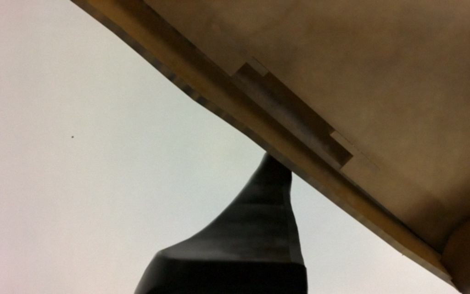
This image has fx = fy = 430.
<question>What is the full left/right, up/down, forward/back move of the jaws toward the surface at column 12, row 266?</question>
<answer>Left by 0.190 m / down by 0.117 m / forward by 0.070 m</answer>
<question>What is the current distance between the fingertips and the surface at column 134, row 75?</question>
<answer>0.141 m</answer>
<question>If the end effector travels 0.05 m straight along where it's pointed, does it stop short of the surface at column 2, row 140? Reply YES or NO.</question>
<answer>YES</answer>
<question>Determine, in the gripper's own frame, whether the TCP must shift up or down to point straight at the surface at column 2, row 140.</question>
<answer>Down</answer>
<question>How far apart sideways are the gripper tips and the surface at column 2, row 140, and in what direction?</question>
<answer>Left by 0.180 m</answer>
